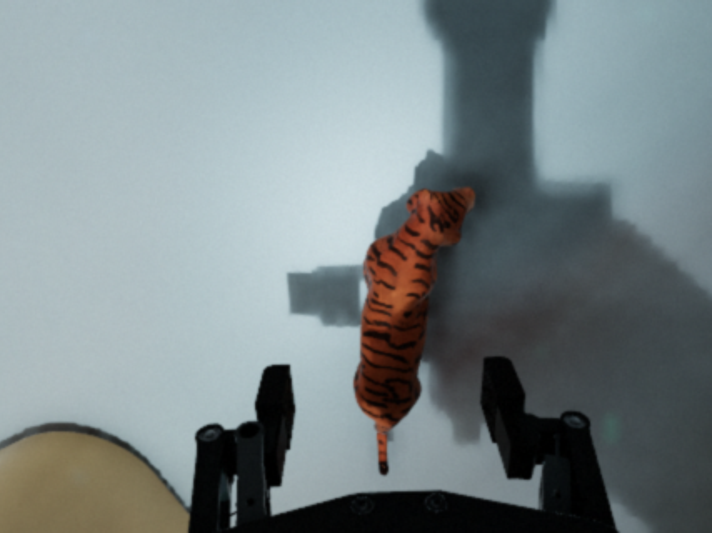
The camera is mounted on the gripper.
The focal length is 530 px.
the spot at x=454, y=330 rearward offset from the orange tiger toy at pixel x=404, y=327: 5.0 centimetres
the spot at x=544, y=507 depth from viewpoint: 11.8 centimetres
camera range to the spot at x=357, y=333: 23.3 centimetres
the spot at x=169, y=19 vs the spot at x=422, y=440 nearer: the spot at x=169, y=19
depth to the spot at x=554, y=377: 23.0 centimetres
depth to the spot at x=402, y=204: 21.6 centimetres
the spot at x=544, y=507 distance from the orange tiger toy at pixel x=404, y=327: 7.3 centimetres
